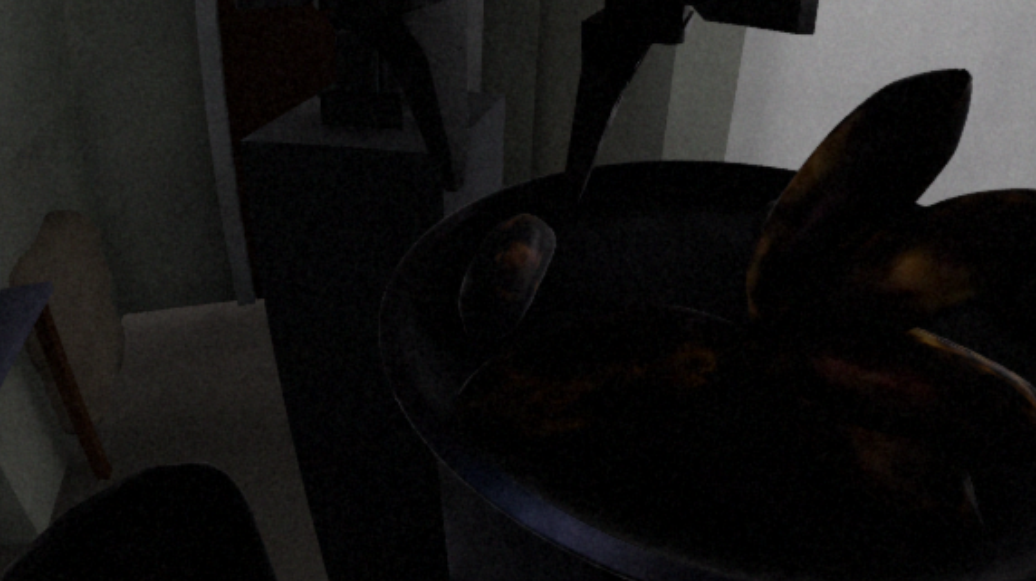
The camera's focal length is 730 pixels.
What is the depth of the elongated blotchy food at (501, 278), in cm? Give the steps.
Real size ≈ 2.7 cm
Edge pixels: (470, 263), (534, 294)
Apparent size = √((534 − 470)² + (294 − 263)²) = 71 px
Distance = focal length × real size / apparent size = 730 × 2.7 / 71 = 27.8 cm
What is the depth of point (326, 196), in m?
0.429
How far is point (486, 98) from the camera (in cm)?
49.9
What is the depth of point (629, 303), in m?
0.279
